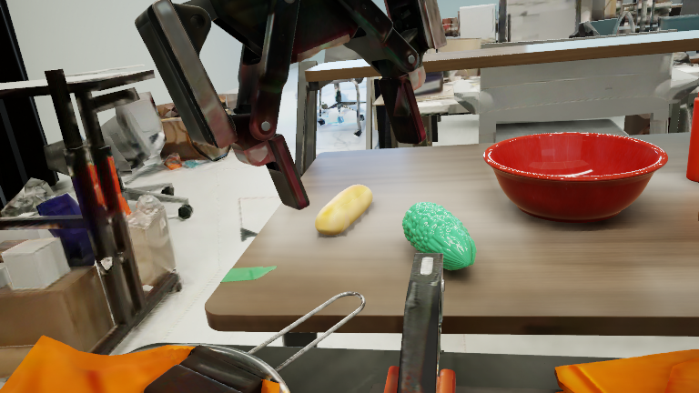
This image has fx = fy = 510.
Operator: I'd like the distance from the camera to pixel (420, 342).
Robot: approximately 21.8 cm
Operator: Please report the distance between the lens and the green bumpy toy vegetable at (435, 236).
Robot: approximately 38.7 cm
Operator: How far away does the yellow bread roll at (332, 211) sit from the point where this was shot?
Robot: approximately 48.0 cm
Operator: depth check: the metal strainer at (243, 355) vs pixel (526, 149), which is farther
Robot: pixel (526, 149)
